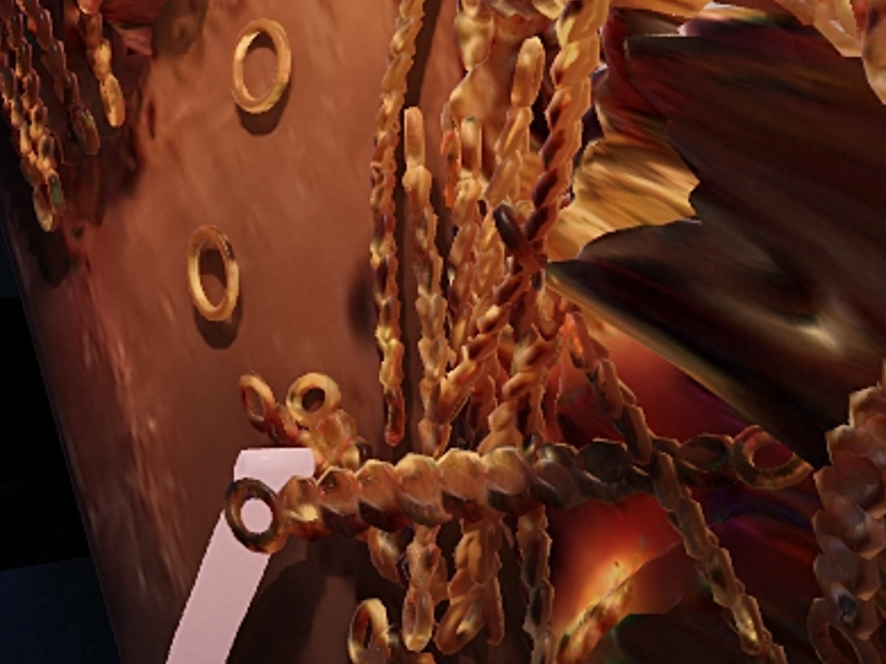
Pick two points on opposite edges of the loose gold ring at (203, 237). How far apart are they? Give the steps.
Actual size ≈ 2.9 cm
Opposite edges: (212, 225), (212, 320)
Size in the image = 320 - 225 = 95 px
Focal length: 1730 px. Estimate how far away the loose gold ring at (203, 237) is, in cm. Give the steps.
Distance from the camera = focal length × actual size / size in the image = 1730 × 2.9 / 95 = 52.8 cm
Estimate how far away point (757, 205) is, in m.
0.316
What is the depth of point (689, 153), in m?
0.316
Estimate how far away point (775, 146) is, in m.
0.304
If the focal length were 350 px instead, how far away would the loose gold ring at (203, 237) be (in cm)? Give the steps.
Distance from the camera = focal length × actual size / size in the image = 350 × 2.9 / 95 = 10.7 cm
